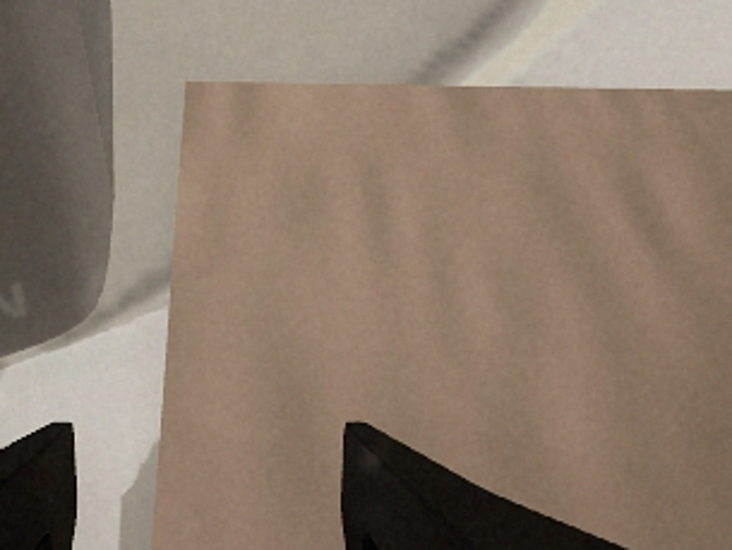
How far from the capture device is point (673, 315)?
0.145 meters

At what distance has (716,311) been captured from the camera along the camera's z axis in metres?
0.148

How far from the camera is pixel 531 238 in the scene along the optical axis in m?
0.149

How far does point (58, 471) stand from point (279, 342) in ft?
0.157

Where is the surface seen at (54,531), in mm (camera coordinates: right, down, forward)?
(-37, 30, 89)

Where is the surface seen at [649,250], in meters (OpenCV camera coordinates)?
(0.050, -0.006, 0.152)

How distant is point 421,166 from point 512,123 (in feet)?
0.079

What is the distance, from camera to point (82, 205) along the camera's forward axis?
4.22 inches

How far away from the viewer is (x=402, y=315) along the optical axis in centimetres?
13.6

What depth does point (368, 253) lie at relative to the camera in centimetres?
14.2

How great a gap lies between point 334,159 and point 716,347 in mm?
73

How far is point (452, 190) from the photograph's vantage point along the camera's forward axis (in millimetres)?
153

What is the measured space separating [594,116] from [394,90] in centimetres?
4.2

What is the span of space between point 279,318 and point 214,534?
3.6cm

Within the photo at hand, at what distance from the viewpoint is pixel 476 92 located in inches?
6.71

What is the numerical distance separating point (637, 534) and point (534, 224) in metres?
0.054

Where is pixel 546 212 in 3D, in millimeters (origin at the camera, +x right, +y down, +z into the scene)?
(33, -13, 154)

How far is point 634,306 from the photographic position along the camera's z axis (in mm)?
145
